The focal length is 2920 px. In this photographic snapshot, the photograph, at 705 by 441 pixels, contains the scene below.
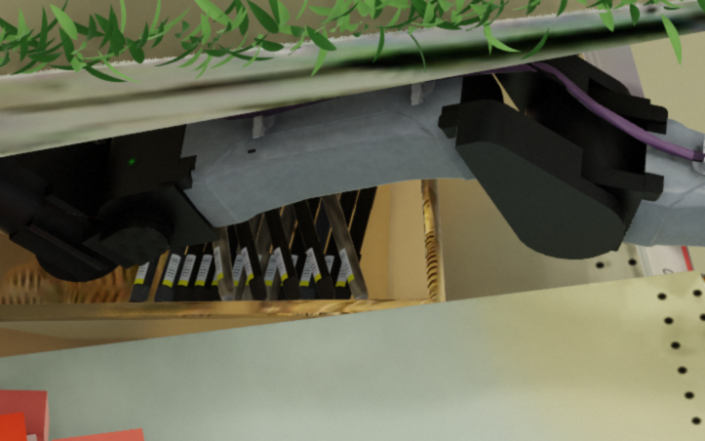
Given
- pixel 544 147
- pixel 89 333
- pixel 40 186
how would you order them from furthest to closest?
pixel 89 333 > pixel 40 186 > pixel 544 147

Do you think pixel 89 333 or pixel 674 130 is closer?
pixel 674 130

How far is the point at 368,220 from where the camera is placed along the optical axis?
1963 mm

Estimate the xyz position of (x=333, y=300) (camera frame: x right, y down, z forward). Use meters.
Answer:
(-0.012, 0.050, 1.835)

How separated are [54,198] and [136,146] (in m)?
0.06

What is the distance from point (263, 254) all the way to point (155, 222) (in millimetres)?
248

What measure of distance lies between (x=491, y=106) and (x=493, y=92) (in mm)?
64

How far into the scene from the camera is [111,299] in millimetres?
1926

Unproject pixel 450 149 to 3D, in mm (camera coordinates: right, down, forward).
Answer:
(55, -39, 1625)

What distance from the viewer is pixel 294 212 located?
1951 millimetres

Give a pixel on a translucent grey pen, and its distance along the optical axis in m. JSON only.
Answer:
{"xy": [344, 252], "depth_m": 1.931}

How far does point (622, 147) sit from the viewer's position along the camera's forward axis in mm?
1662

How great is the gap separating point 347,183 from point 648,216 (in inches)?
6.83

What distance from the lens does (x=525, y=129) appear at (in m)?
1.61

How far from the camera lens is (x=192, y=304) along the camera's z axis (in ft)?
5.99

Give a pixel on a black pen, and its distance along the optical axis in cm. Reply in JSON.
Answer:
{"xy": [314, 245], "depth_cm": 193.1}

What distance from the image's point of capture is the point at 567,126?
1.65 m

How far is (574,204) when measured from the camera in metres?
1.63

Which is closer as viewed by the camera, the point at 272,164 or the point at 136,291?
the point at 272,164
